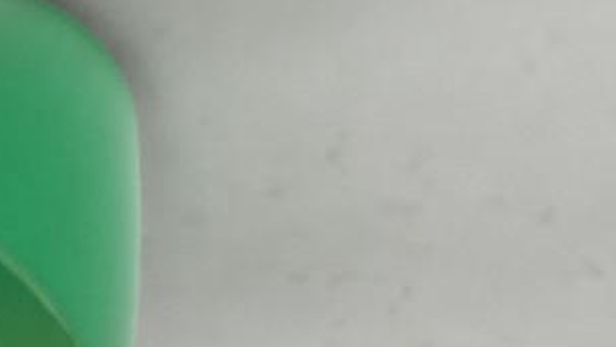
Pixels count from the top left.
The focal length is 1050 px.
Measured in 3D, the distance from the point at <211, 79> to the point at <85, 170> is 0.053 meters.
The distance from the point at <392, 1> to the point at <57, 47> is 0.055 meters.
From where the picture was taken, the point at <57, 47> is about 0.157 meters away.
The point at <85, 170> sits 0.134 meters from the camera.
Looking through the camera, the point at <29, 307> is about 0.184 meters away.
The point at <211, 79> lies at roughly 0.183 meters from the camera.
